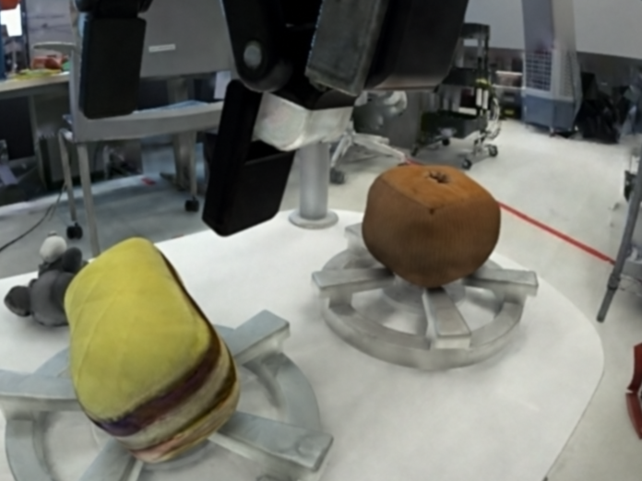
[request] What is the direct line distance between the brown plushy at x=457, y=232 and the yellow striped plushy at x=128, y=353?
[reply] Roughly 16.4 cm.
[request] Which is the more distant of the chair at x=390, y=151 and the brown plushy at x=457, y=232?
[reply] The chair.
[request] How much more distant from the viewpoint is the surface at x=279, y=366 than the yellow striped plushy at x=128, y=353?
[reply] Roughly 8.3 cm.
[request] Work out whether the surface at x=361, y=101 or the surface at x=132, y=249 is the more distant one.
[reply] The surface at x=361, y=101.
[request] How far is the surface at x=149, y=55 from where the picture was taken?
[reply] Roughly 87.5 cm.
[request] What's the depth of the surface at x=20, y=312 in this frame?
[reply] Roughly 19.5 cm.
